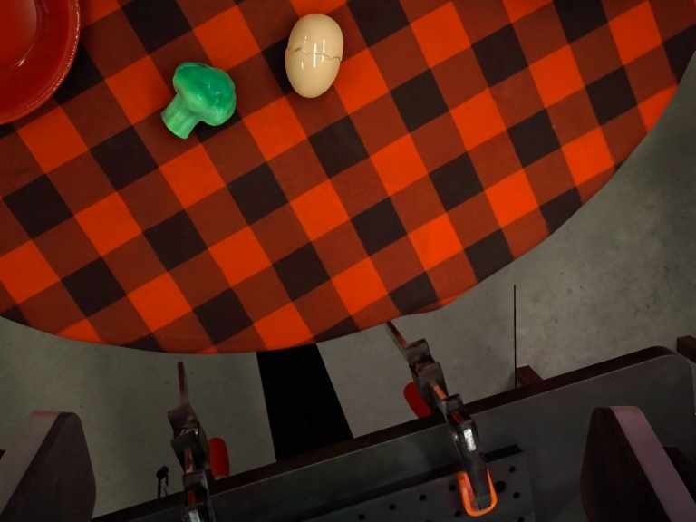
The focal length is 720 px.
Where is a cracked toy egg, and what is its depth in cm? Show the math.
Location: (300, 64)
Edge pixels: (286, 70), (334, 79)
Size in pixels = √((334 − 286)² + (79 − 70)²) = 49 px
True size ≈ 3.9 cm
Depth = focal length × true size ÷ size in pixels = 720 × 3.9 ÷ 49 = 57.3 cm
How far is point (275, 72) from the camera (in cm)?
60.2
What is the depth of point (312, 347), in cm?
92.7
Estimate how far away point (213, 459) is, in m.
0.678
